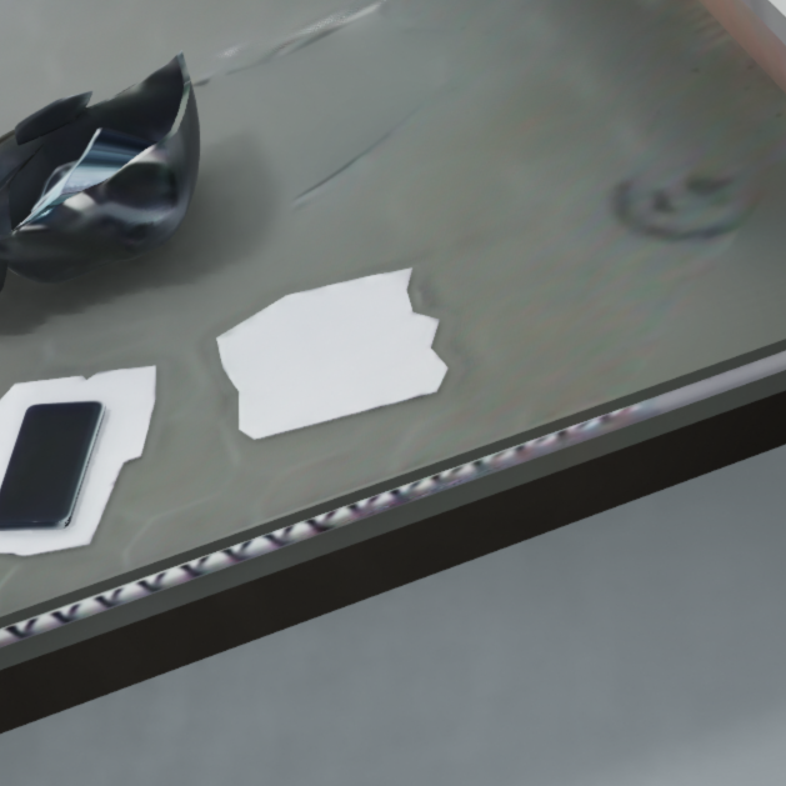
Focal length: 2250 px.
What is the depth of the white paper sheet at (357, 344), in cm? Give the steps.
Real size: about 20.9 cm
Edges: (230, 378), (438, 323)
Size in pixels = sqrt((438 - 230)^2 + (378 - 323)^2) = 215 px
Distance = focal length * real size / size in pixels = 2250 * 20.9 / 215 = 218.7 cm
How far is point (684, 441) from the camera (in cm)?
257.4
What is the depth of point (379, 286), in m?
2.251
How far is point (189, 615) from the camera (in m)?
2.511
